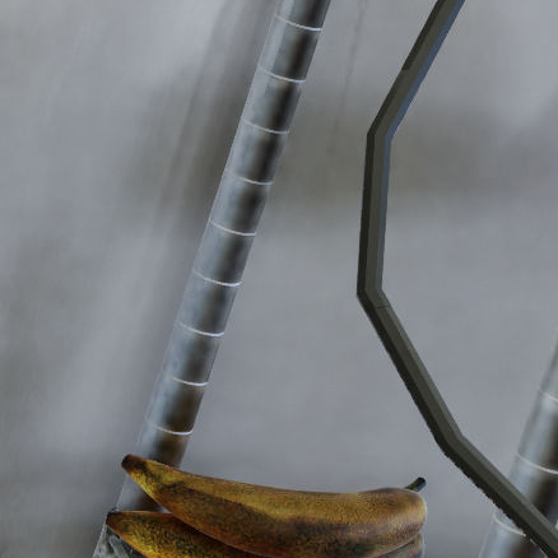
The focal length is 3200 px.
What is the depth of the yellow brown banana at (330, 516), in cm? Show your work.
Actual span ≈ 12.9 cm
Edges: (159, 503), (424, 524)
Span in the image = √((424 − 159)² + (524 − 503)²) = 266 px
Depth = focal length × actual span / span in the image = 3200 × 12.9 / 266 = 155.2 cm
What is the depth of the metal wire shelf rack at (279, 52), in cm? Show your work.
Actual span ≈ 2.2 cm
Edges: (220, 183), (267, 198)
Span in the image = √((267 − 220)² + (198 − 183)²) = 49 px
Depth = focal length × actual span / span in the image = 3200 × 2.2 / 49 = 143.7 cm
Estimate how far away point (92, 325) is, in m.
1.510
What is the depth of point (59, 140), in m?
1.471
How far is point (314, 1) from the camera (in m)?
1.445
